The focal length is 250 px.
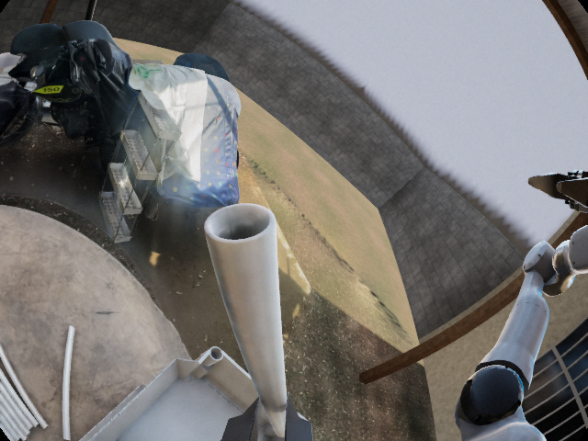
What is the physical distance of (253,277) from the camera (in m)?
0.047

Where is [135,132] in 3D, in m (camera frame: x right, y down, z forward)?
(-0.876, -0.485, 1.117)

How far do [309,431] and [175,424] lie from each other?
0.248 metres

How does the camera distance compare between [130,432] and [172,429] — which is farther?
[172,429]

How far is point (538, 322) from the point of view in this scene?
9.64 inches

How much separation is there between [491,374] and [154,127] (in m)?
1.268

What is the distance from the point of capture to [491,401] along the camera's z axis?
0.619 feet

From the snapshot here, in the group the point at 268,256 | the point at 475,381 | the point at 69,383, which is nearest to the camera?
the point at 268,256

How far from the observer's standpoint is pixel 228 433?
75 millimetres

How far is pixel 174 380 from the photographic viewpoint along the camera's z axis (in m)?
0.244

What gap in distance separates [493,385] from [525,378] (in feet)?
0.203

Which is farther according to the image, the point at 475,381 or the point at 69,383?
the point at 69,383

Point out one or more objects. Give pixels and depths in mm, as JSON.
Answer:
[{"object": "perforated metal rack", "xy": [121, 187], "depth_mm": 1140}]

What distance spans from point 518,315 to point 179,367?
1.757 ft

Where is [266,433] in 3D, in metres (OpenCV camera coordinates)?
(-0.039, 0.304, 0.261)

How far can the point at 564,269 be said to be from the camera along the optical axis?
0.257m

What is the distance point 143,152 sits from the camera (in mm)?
1095

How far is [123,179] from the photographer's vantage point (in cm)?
118.2
